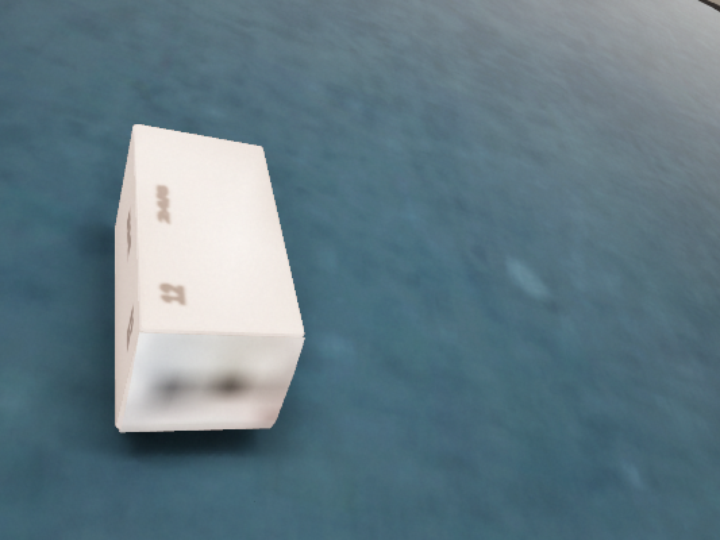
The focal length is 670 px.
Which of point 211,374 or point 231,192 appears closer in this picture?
point 211,374

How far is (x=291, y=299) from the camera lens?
4.91 inches

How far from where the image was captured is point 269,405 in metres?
0.13

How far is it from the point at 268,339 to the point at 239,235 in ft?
0.08

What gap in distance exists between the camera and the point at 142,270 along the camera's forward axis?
0.381 ft

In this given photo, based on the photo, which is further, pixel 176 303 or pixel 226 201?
pixel 226 201

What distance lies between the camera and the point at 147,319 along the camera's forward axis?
0.11 metres

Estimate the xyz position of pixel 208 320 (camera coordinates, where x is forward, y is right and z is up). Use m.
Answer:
(0.114, -0.026, -0.009)

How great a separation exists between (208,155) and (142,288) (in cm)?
4.2

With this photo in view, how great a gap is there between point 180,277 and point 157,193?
0.02m

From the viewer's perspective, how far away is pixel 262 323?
0.387 ft

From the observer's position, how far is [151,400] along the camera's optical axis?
0.12 metres

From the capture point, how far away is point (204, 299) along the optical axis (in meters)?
0.12

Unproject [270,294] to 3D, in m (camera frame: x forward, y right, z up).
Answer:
(0.124, -0.017, -0.005)

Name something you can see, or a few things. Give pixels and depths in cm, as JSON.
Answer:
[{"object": "small white box", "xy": [188, 346], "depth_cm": 11.3}]

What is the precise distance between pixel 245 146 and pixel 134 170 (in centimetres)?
2.8

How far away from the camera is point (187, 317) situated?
0.370 feet
